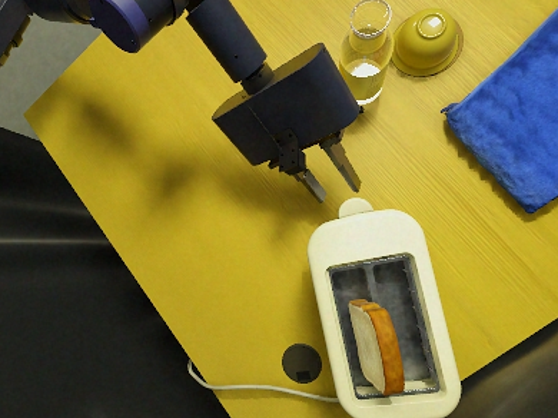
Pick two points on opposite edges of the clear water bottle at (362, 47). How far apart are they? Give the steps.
True span ≈ 6.0 cm
Edge pixels: (340, 42), (390, 55)
Apparent span = √((390 − 340)² + (55 − 42)²) = 52 px
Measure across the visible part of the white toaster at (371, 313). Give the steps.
True span ≈ 12.1 cm
Edge pixels: (322, 324), (439, 299)
Apparent span = √((439 − 322)² + (324 − 299)²) = 120 px
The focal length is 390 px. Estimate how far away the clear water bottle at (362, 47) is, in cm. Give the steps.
Depth = focal length × true span ÷ apparent span = 390 × 6.0 ÷ 52 = 45.0 cm
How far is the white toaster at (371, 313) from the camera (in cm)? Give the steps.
Depth = focal length × true span ÷ apparent span = 390 × 12.1 ÷ 120 = 39.3 cm
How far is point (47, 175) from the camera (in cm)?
135.1
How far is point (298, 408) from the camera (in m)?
0.586
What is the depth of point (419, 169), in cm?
55.9
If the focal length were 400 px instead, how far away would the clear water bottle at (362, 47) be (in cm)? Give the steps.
Depth = focal length × true span ÷ apparent span = 400 × 6.0 ÷ 52 = 46.2 cm
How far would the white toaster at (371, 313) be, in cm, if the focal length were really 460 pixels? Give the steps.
Depth = focal length × true span ÷ apparent span = 460 × 12.1 ÷ 120 = 46.4 cm
